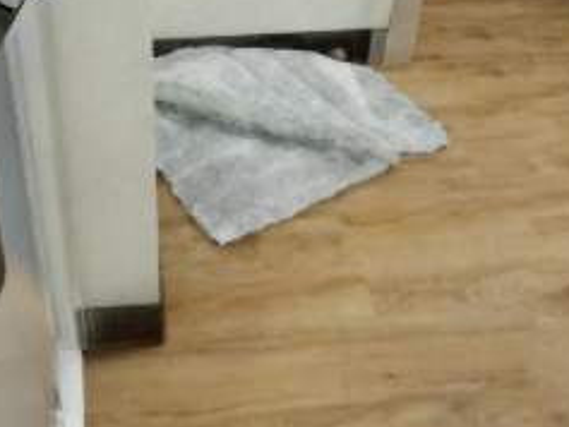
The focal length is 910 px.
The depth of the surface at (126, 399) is 4.9 ft.
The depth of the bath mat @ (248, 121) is 6.6 ft.
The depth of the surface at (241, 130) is 6.6 ft.
